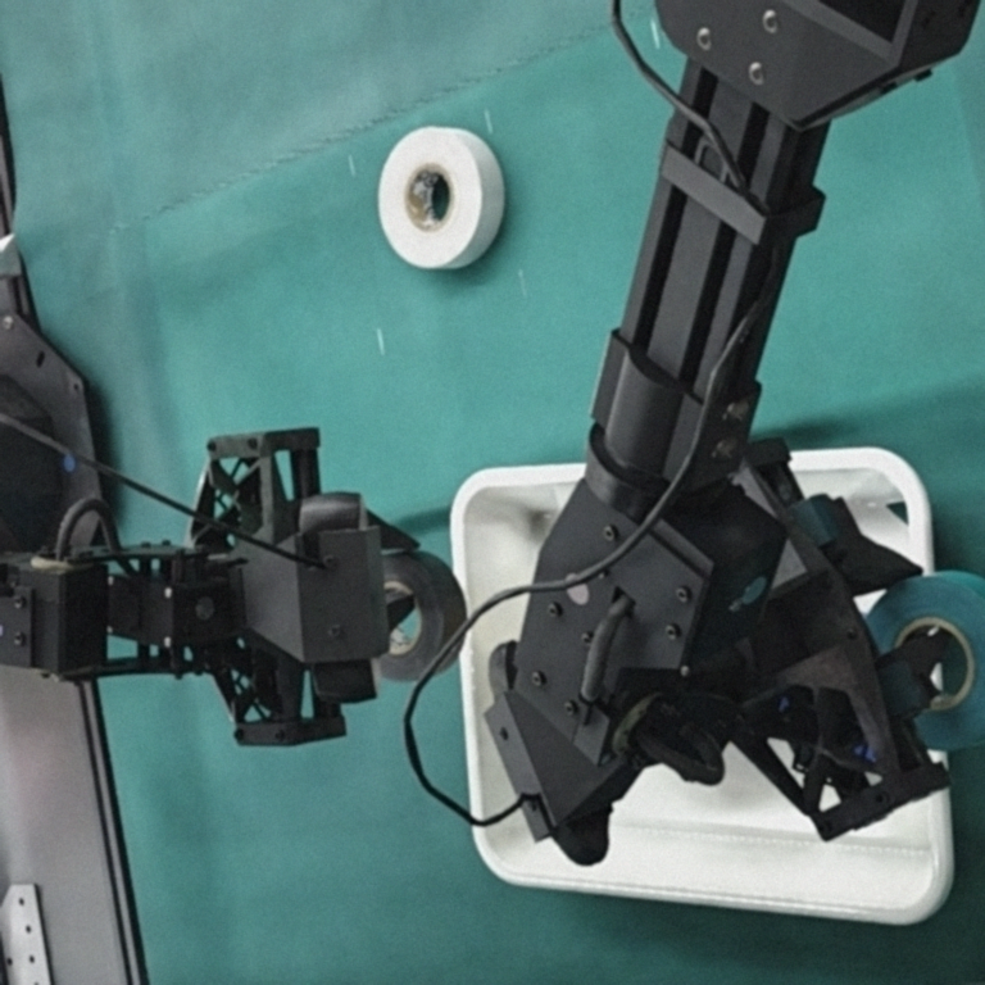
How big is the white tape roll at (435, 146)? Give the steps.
Physical size ≈ 7.6 cm
Edges: (441, 128), (441, 268)
Apparent size = 268 - 128 = 140 px
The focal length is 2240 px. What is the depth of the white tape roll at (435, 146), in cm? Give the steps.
Distance from the camera = focal length * physical size / apparent size = 2240 * 7.6 / 140 = 121.6 cm
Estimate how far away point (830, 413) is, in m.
1.094
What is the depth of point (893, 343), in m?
1.068
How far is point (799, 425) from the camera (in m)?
1.108
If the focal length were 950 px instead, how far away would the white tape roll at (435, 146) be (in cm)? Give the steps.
Distance from the camera = focal length * physical size / apparent size = 950 * 7.6 / 140 = 51.6 cm
